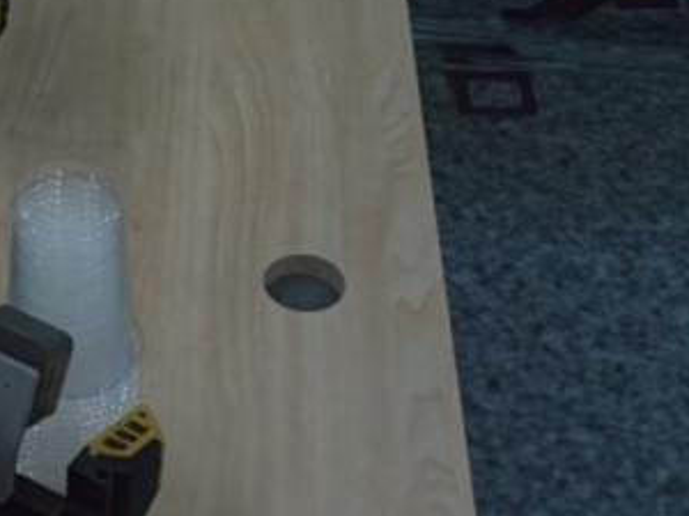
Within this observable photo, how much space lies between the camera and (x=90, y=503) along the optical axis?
0.617 meters

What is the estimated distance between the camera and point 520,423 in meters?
1.584

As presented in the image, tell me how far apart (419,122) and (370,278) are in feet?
0.525

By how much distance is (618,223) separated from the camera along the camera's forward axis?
184.8 cm

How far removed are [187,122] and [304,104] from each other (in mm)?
84

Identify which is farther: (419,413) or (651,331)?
(651,331)

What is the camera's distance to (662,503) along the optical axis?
1.524 meters

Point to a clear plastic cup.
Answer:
[83, 287]

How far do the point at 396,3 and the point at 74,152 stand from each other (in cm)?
29.5

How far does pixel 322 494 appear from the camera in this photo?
2.414ft

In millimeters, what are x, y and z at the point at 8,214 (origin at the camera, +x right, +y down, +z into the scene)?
(-209, -27, 865)

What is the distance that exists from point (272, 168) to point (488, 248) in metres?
0.895

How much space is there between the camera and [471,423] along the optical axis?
1577 mm

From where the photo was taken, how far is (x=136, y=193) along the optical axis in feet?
2.926

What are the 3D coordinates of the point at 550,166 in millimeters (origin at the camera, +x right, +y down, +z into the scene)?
(272, -122, 1919)

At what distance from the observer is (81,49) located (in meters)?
0.997
